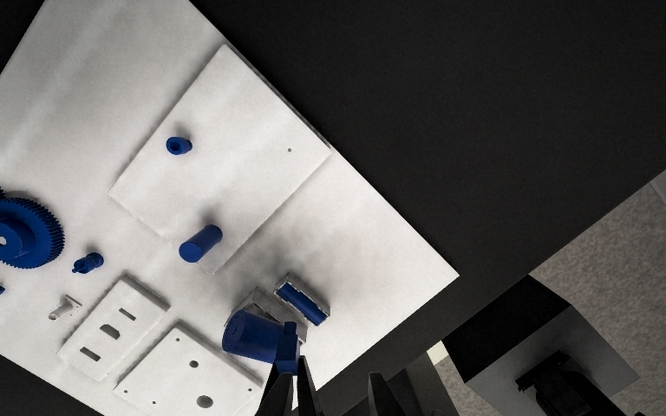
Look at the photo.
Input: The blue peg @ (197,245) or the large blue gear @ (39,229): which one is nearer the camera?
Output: Looks like the blue peg.
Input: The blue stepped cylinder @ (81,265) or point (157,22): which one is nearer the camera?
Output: Looks like point (157,22).
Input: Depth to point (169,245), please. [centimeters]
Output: 23.4 cm from the camera.
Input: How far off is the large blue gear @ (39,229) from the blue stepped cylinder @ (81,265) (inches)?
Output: Straight line: 1.8 in.
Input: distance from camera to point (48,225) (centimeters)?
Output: 21.8 cm or so.
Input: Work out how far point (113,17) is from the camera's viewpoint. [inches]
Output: I'd say 7.3 in.
